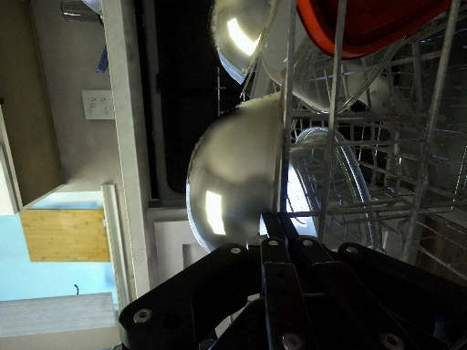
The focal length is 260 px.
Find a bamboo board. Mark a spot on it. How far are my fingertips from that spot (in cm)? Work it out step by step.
Where the fingertips would meet: pixel (273, 226), depth ≈ 17.0 cm
Bamboo board: pixel (77, 234), depth ≈ 134.6 cm
Ahead = object depth - fingertip depth = 134.6 - 17.0 = 117.6 cm
Right of the fingertips ≈ -82.6 cm
Down from the fingertips ≈ 27.3 cm
Straight-line distance = √(ahead² + right² + down²) = √(117.6² + (-82.6)² + 27.3²) = 146.3 cm
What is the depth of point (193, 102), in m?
1.185
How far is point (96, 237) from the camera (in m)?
1.350
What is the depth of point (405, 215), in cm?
23.3
